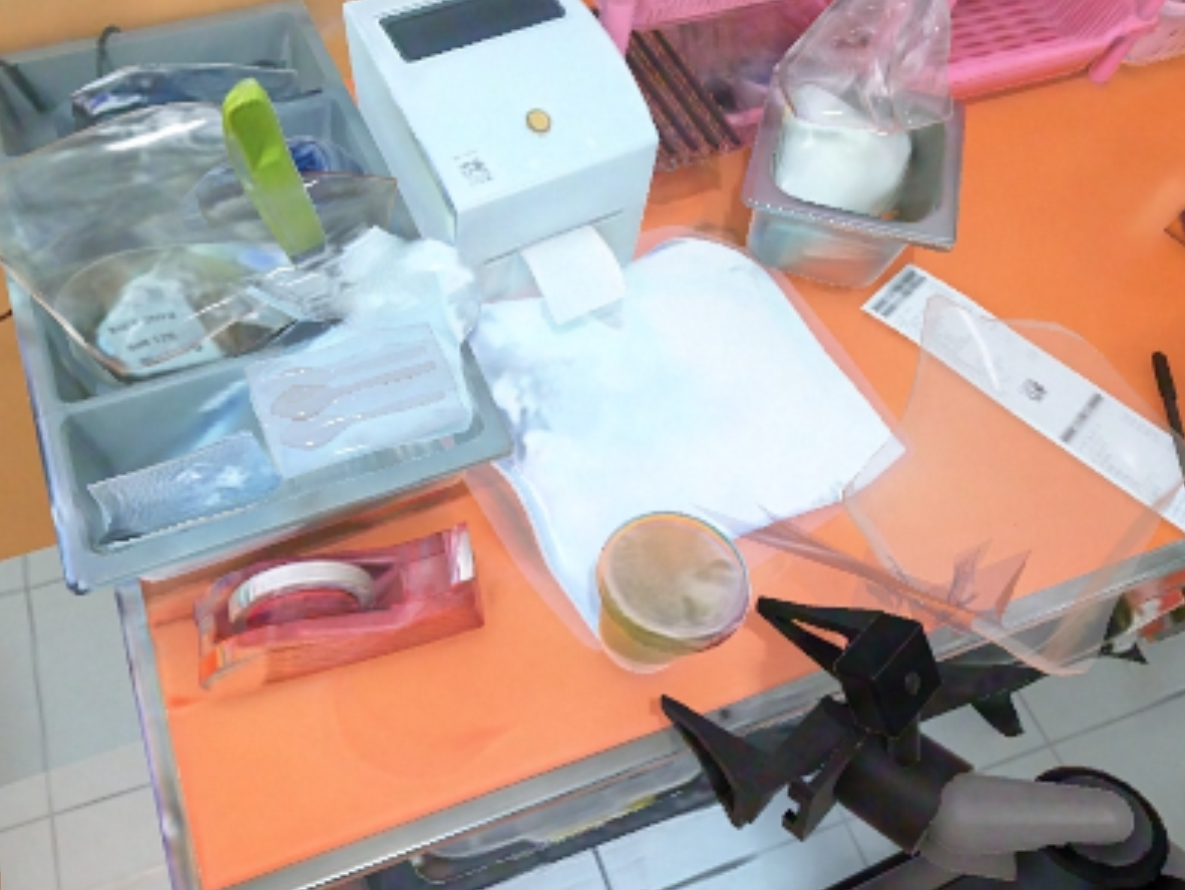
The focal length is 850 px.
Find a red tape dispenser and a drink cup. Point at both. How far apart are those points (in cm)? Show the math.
Red tape dispenser: pixel (419, 614), depth: about 54.5 cm
Drink cup: pixel (645, 611), depth: about 49.8 cm
Offset across the image: about 13.6 cm
Depth offset = 54.5 - 49.8 = 4.7 cm
Distance = sqrt(offset across the image^2 + depth offset^2) = sqrt(13.6^2 + 4.7^2) = 14.4 cm
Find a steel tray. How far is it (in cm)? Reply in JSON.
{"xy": [924, 187], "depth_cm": 70.2}
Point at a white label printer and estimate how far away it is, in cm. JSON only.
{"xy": [494, 121], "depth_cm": 59.7}
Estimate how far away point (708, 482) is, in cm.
63.4
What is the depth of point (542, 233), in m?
0.642
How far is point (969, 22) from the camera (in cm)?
90.8
